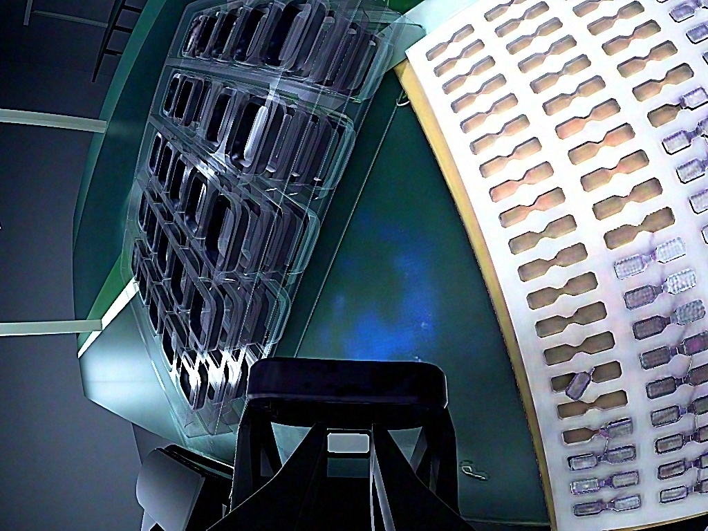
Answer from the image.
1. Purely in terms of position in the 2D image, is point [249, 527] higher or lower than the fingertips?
Lower.
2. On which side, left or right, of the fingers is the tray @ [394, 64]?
Right.
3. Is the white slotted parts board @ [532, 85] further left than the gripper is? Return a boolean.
False
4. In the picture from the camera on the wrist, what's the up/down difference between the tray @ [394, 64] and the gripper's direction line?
13.4 cm up.
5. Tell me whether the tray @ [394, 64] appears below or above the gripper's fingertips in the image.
Above.
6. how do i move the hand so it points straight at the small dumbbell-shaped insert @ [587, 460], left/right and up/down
11.8 cm right / 5.7 cm down.
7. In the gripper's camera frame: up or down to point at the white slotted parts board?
Up.
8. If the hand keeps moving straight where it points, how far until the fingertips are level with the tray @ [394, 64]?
16.9 cm.
